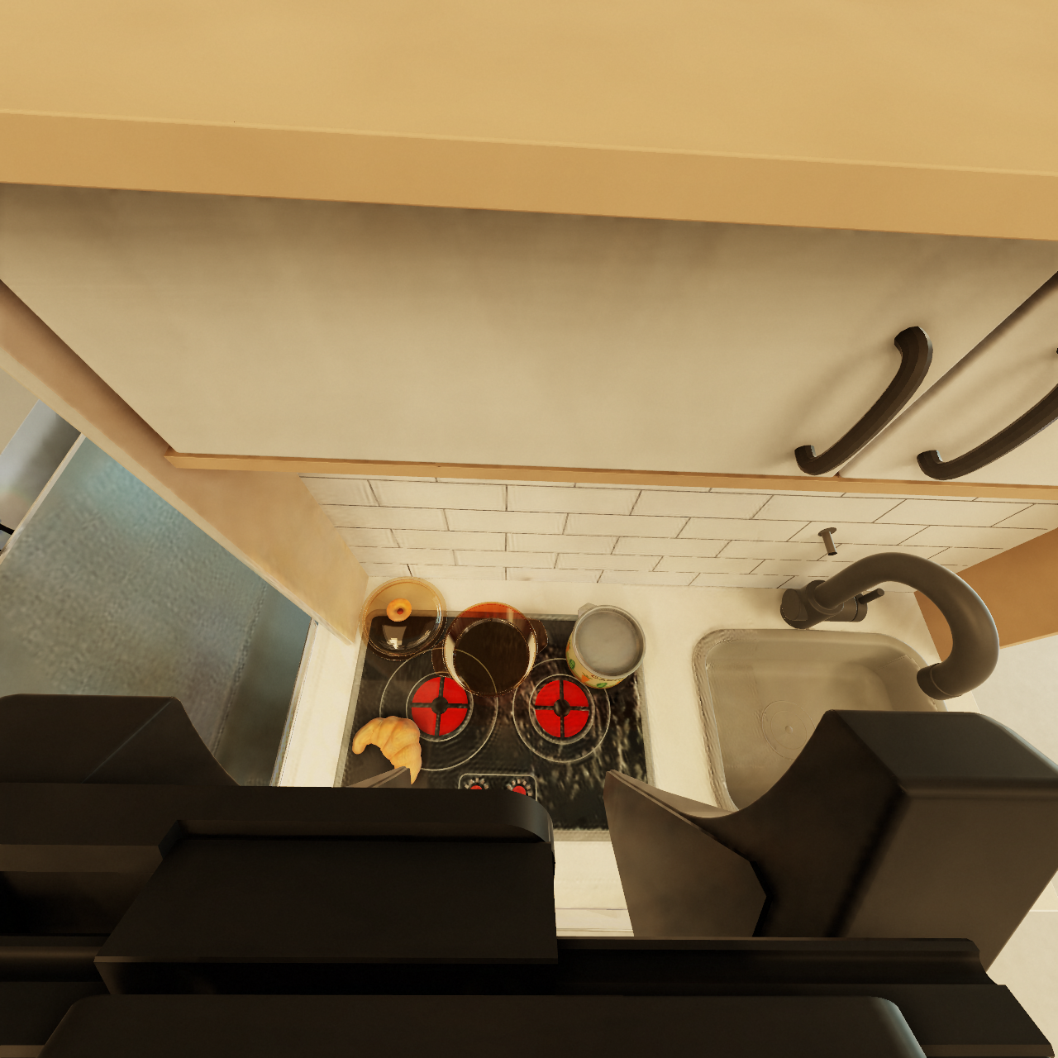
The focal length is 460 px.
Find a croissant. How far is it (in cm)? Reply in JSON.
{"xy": [396, 745], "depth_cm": 38.7}
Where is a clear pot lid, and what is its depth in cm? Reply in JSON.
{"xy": [402, 625], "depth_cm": 44.4}
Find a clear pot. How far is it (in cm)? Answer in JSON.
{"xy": [492, 660], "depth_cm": 44.6}
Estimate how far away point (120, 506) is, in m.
0.410
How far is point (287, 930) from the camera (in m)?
0.030
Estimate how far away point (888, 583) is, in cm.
48.5
